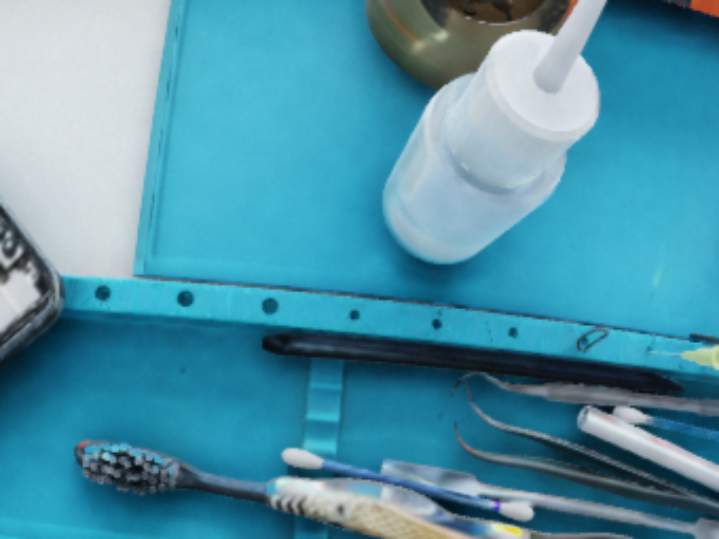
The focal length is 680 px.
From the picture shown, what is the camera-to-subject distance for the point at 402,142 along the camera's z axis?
0.224 meters

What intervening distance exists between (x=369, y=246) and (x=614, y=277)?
0.282 ft

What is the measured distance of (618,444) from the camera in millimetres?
207

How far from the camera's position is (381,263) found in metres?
0.214

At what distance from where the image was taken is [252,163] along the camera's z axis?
0.215 metres

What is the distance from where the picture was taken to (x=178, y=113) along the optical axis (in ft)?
0.706

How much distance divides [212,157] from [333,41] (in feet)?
0.196

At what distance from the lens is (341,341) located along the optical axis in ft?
0.653

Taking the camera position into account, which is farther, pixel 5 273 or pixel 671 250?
pixel 671 250

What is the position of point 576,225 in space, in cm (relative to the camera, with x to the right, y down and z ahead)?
(7.4, -1.7, 22.7)

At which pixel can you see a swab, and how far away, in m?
(309, 459), 0.192 m

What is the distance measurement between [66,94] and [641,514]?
0.240 metres

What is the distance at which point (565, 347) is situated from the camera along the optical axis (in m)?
0.206

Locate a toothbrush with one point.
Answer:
(417, 521)

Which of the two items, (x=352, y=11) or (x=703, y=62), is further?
(x=703, y=62)

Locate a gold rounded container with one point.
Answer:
[436, 49]

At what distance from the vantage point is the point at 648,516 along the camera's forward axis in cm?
20.7

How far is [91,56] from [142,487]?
147mm

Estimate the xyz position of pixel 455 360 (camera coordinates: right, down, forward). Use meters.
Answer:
(0.029, 0.027, 0.203)

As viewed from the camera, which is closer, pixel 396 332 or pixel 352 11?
pixel 396 332
